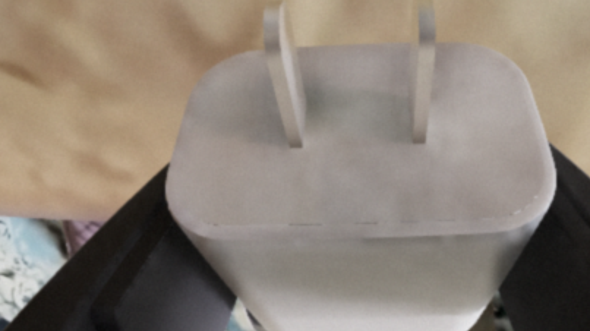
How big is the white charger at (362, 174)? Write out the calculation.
Physical size ≈ 4.4 cm
Opposite edges: (224, 60), (498, 286)
Size in pixels = √((498 - 224)² + (286 - 60)²) = 355 px
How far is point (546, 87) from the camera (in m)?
0.20
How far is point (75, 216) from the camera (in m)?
0.29
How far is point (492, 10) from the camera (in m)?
0.17
